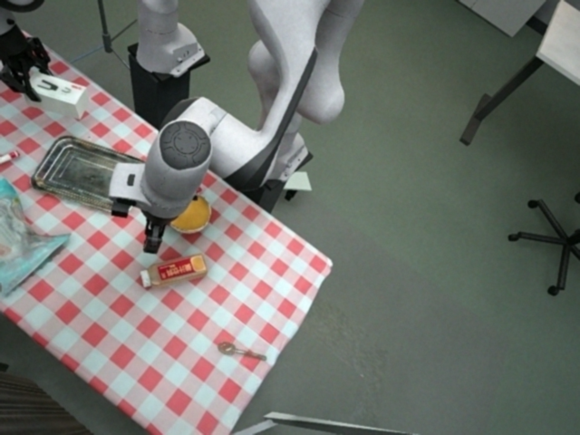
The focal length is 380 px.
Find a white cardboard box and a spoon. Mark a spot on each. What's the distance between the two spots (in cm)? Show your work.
White cardboard box: at (56, 93), depth ≈ 91.1 cm
Spoon: at (229, 348), depth ≈ 91.9 cm
Difference across the image ≈ 74.5 cm
Depth difference = 91.9 − 91.1 = 0.8 cm
Straight-line distance = √(difference across the image² + depth difference²) = √(74.5² + 0.8²) = 74.5 cm
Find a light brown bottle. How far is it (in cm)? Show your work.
Position in the image: (190, 263)
Edges: (149, 277), (205, 264)
Apparent size = √((205 − 149)² + (277 − 264)²) = 57 px
Physical size ≈ 13.5 cm
Distance from the camera = focal length × physical size ÷ apparent size = 380 × 13.5 ÷ 57 = 90.0 cm
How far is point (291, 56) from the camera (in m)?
0.55
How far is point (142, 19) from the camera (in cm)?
107.8
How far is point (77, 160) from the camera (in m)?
1.02
